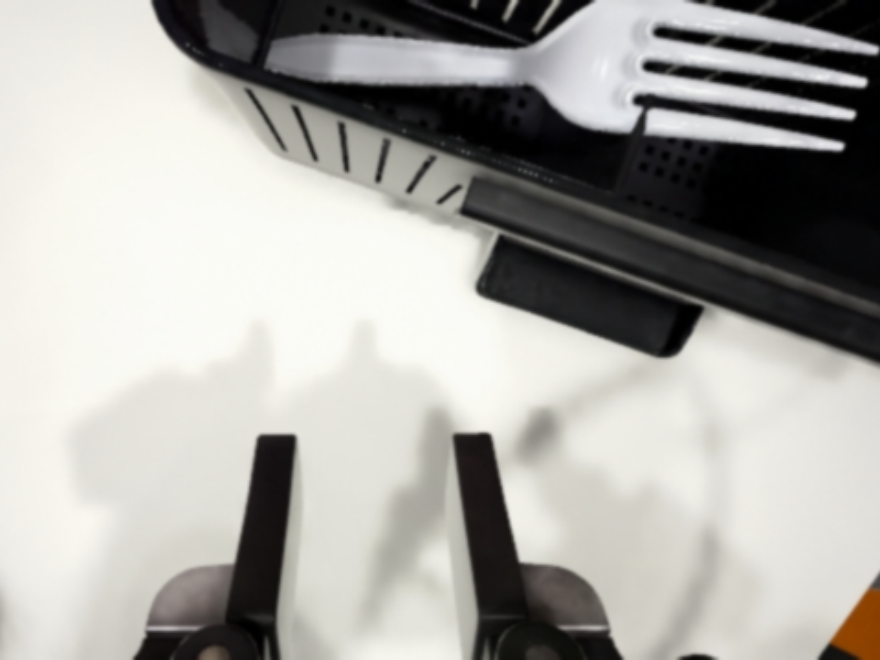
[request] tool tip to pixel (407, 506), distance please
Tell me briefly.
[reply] About 12.6 cm straight-line.
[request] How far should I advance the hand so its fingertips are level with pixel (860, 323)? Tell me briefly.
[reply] Estimated 3.2 cm.
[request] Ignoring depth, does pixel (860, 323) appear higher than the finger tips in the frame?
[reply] Yes.
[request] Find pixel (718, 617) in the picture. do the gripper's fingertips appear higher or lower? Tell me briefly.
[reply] In the picture, the gripper's fingertips appear higher than pixel (718, 617).
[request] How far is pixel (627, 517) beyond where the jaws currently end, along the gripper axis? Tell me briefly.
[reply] 7.3 cm ahead.
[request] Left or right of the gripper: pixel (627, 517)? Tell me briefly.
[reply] Hmm, right.
